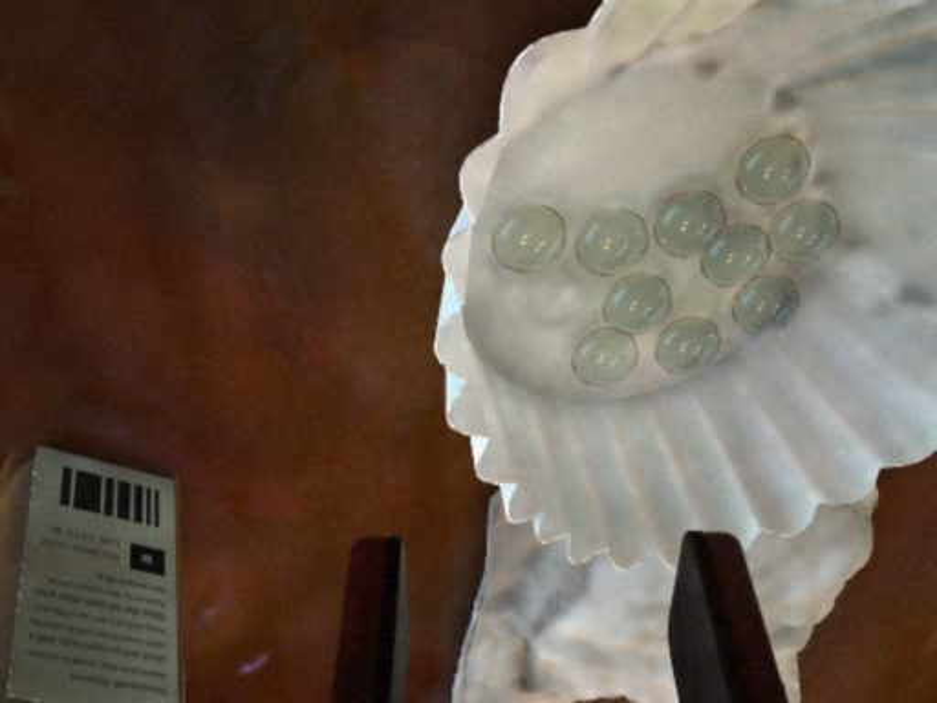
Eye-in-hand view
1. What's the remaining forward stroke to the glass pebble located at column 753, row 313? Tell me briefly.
133 mm or so.
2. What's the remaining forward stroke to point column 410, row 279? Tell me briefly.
124 mm or so.
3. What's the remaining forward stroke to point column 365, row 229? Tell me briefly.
121 mm or so.
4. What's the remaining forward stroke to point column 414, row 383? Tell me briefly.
126 mm or so.
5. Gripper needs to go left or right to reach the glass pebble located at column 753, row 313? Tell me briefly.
Looks like right.
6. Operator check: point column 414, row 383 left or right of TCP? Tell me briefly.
It's left for point column 414, row 383.
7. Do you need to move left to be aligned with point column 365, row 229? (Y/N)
Y
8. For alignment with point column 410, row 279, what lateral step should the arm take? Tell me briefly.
It's 23 mm to the left.
